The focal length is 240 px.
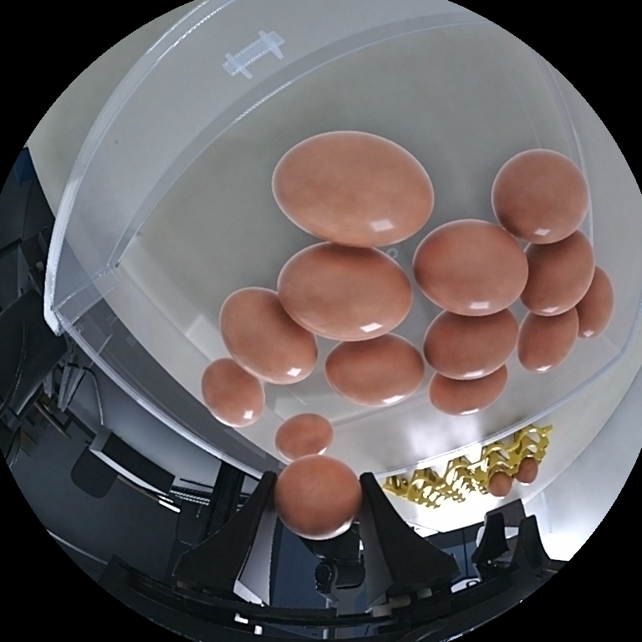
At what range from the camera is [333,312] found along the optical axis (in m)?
0.082

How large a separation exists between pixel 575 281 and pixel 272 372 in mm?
151

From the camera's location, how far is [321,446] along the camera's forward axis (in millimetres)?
163

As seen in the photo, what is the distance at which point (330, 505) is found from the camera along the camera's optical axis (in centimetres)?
7.1

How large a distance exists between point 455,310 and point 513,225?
45 mm

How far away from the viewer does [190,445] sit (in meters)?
0.313

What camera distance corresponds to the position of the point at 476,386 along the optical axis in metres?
0.115

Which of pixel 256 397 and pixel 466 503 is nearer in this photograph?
pixel 256 397

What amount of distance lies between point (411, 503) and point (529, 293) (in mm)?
561

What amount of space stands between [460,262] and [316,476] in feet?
0.313

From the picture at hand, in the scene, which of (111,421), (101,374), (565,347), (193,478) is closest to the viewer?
(565,347)

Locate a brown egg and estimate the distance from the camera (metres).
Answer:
(314,504), 0.071 metres

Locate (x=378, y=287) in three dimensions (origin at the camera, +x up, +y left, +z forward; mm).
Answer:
(12, -20, 81)

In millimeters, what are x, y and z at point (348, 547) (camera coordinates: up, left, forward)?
(-442, -53, 311)

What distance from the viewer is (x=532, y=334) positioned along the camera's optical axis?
4.10 inches

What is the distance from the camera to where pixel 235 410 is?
13.1 cm

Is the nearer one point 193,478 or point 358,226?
point 358,226

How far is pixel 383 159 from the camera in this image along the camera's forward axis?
5.4 centimetres
